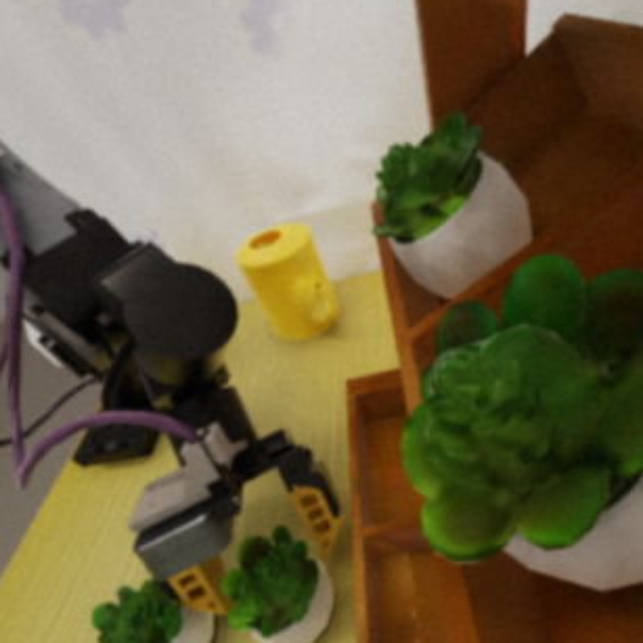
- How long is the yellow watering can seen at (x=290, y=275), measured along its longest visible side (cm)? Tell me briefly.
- Roughly 14.4 cm.
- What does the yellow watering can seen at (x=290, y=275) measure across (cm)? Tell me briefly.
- About 8.6 cm, judging by the image.
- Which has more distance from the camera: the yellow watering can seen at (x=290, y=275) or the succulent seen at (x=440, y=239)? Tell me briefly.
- The yellow watering can lies farther out.
